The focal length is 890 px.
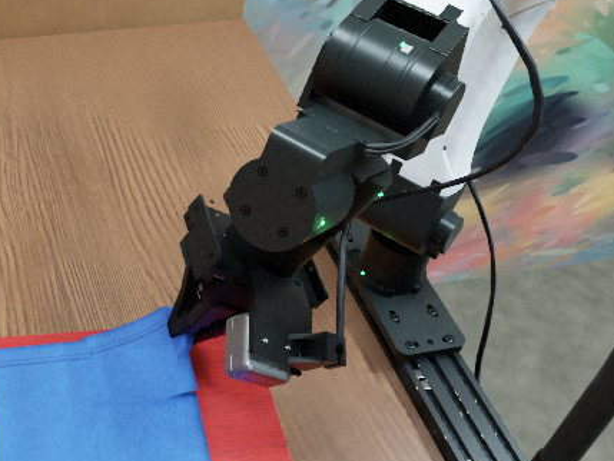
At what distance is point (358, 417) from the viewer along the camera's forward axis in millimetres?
850

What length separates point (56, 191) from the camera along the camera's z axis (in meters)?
0.979

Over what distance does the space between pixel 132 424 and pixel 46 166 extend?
0.454 metres

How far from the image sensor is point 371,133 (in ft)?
1.892

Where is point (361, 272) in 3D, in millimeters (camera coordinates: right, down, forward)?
(48, 42, 922)

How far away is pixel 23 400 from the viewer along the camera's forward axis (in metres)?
0.647

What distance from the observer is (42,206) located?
957 mm

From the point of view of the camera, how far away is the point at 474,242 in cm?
199.7

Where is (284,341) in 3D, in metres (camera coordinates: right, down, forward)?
(-0.018, 0.073, 0.597)

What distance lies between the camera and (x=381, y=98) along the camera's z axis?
0.563 meters

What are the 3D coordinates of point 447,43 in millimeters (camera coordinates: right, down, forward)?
(79, -112, 564)

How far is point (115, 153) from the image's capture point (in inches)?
41.14

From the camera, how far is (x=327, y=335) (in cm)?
59.3
